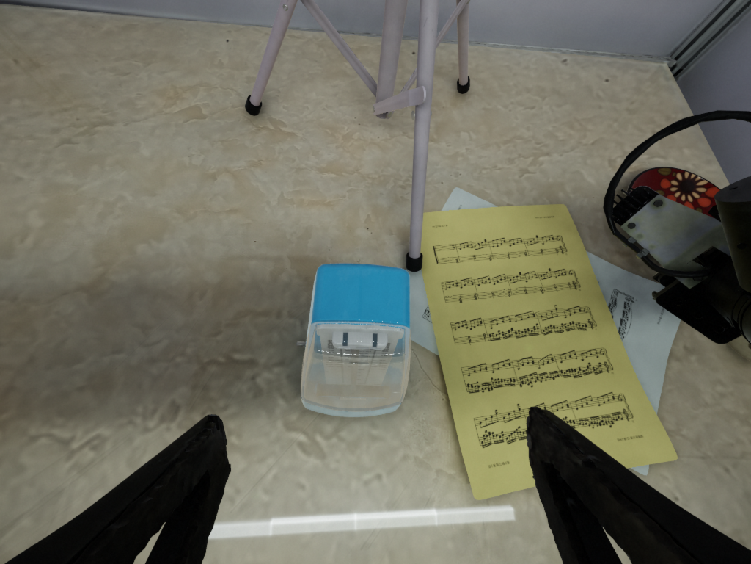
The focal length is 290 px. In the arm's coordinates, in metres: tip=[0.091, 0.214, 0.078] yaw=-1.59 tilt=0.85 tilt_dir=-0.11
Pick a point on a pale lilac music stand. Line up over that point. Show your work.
Pale lilac music stand: pixel (389, 43)
Where the gripper would land: (362, 407)
Offset right in the image ≈ 0.023 m
Offset up in the image ≈ 0.309 m
Image right, in the arm's axes = (cos(yaw), sin(yaw)) = (cos(-1.59), sin(-1.59)) = (-0.019, -1.000)
Image up, in the arm's axes = (-sin(yaw), cos(yaw)) = (1.000, -0.019)
Move = offset right · image right + offset up · image up = 0.023 · (-0.019, -1.000) + 0.309 · (1.000, -0.019) = (0.309, -0.029) m
Target = tip + move = (0.091, 0.214) + (0.309, -0.029) = (0.400, 0.185) m
Length of the move = √(0.309² + (-0.029)²) = 0.310 m
Already lined up (within 0.02 m)? 0.310 ≥ 0.02, so no
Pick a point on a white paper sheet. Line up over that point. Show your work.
White paper sheet: pixel (645, 319)
Where the gripper would land: (362, 407)
Offset right in the image ≈ 0.329 m
Offset up in the image ≈ 0.082 m
Image right, in the arm's axes = (cos(yaw), sin(yaw)) = (cos(-1.59), sin(-1.59)) = (-0.019, -1.000)
Image up, in the arm's axes = (-sin(yaw), cos(yaw)) = (1.000, -0.019)
Move = offset right · image right + offset up · image up = 0.329 · (-0.019, -1.000) + 0.082 · (1.000, -0.019) = (0.076, -0.331) m
Target = tip + move = (0.091, 0.214) + (0.076, -0.331) = (0.167, -0.117) m
Length of the move = √(0.076² + (-0.331)²) = 0.340 m
Already lined up (within 0.02 m)? 0.340 ≥ 0.02, so no
